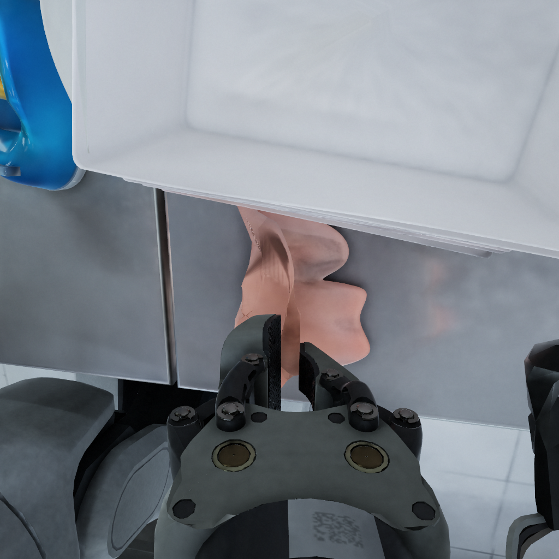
the point at (192, 14) behind the point at (360, 497) (depth) (millimetres): 68
farther from viewpoint the point at (99, 390) vs the point at (230, 218): point at (99, 390)
nearer to lens (the point at (267, 118) / the point at (312, 537)): point at (312, 537)
